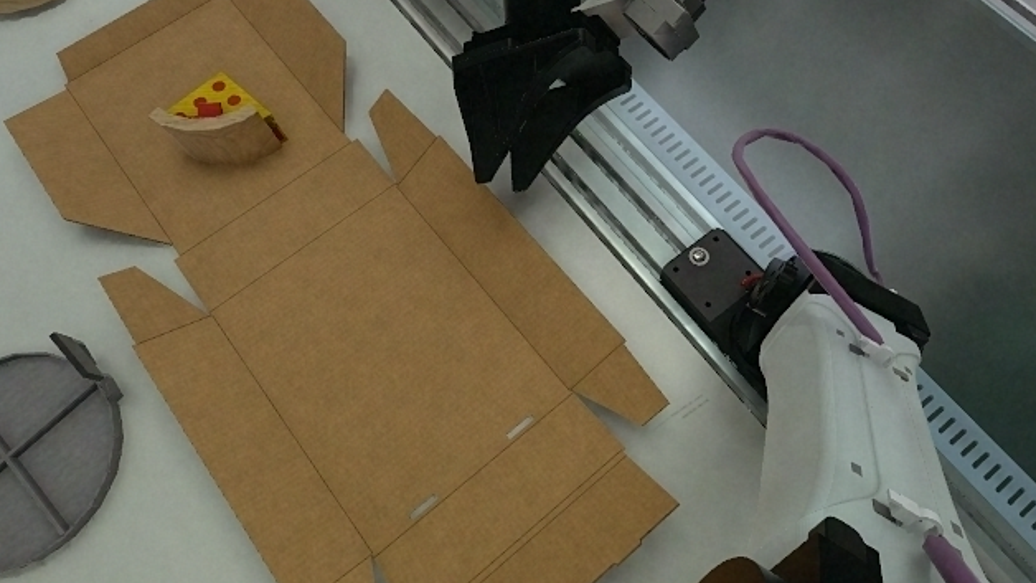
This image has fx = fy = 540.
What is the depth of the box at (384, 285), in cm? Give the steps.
True size ≈ 30.4 cm
Edges: (186, 434), (499, 200)
Size in the image = √((499 − 186)² + (434 − 200)²) = 391 px
Distance from the camera = focal length × true size ÷ size in the image = 540 × 30.4 ÷ 391 = 42.0 cm
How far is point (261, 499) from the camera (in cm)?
39.6
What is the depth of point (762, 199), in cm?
26.0
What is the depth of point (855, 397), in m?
0.210
